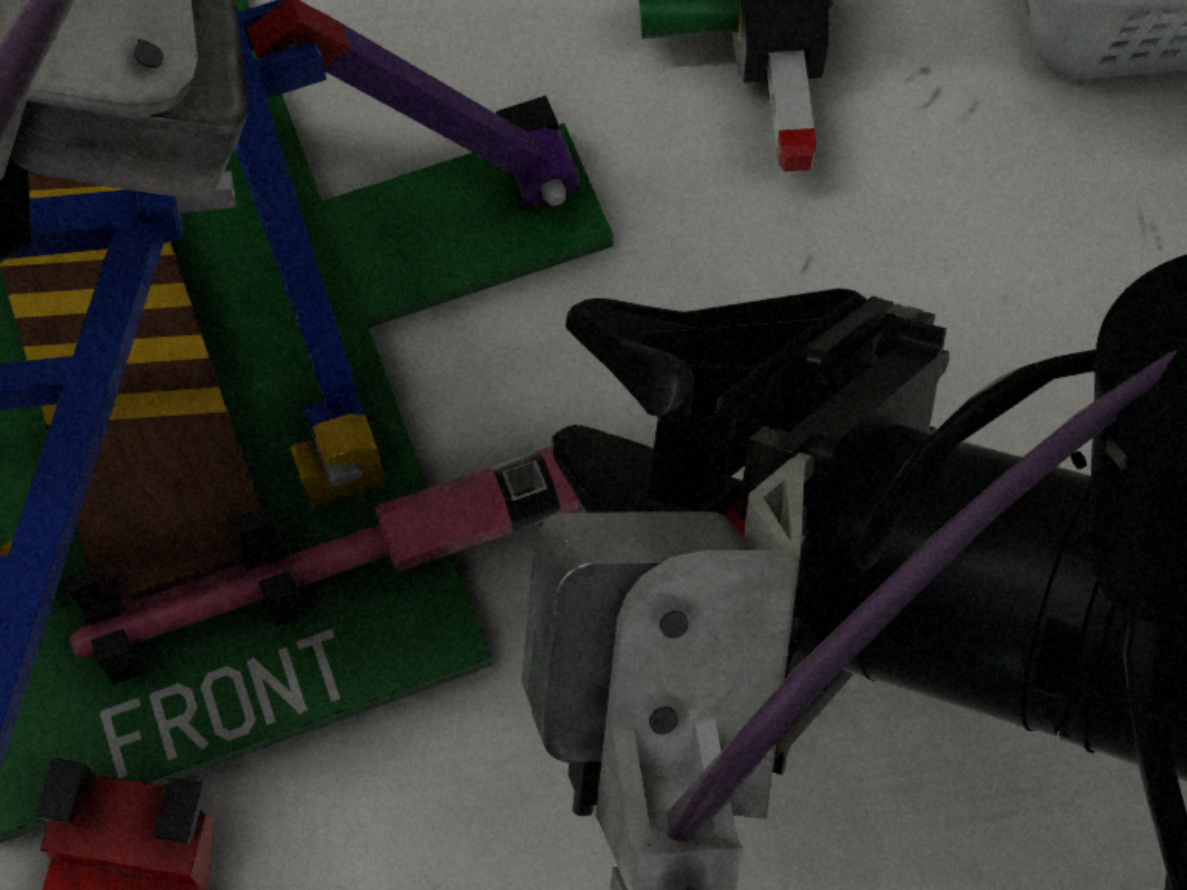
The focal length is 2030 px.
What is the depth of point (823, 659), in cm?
32.7
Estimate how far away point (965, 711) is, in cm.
62.6
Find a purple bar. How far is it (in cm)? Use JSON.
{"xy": [467, 119], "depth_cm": 62.6}
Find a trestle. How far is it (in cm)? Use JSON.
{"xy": [88, 391], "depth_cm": 50.7}
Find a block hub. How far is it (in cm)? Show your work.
Position in the image: (796, 125)
Opposite edges: (784, 51), (799, 171)
Apparent size = sqrt((799 - 784)^2 + (171 - 51)^2) = 121 px
Actual size: about 4.3 cm
Distance from the camera = focal length * actual size / apparent size = 2030 * 4.3 / 121 = 72.1 cm
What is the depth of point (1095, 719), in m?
0.420
